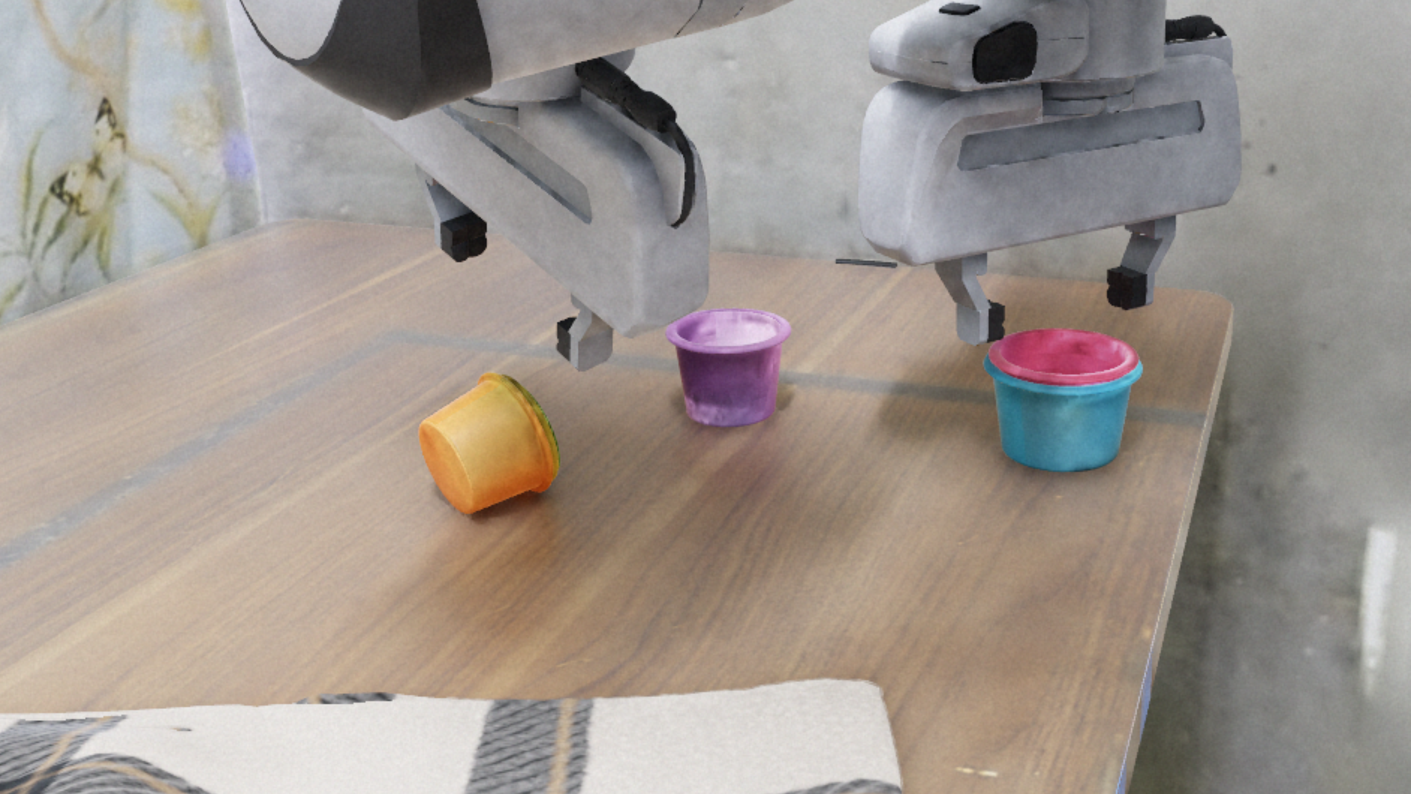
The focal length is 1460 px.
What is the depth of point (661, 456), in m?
0.720
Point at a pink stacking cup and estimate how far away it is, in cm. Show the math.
Location: (1037, 351)
Opposite edges: (988, 357), (1138, 357)
Size in pixels = 1138 - 988 = 150 px
Real size ≈ 7.0 cm
Depth = focal length * real size / size in pixels = 1460 * 7.0 / 150 = 68.1 cm
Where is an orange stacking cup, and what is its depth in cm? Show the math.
Location: (471, 469)
Opposite edges: (459, 397), (509, 497)
Size in pixels = sqrt((509 - 459)^2 + (497 - 397)^2) = 112 px
Real size ≈ 5.0 cm
Depth = focal length * real size / size in pixels = 1460 * 5.0 / 112 = 65.2 cm
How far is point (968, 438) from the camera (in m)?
0.732
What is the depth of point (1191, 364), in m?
0.821
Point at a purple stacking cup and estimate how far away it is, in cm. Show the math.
Location: (736, 361)
Opposite edges: (678, 367), (780, 367)
Size in pixels = 780 - 678 = 102 px
Real size ≈ 5.2 cm
Depth = focal length * real size / size in pixels = 1460 * 5.2 / 102 = 74.4 cm
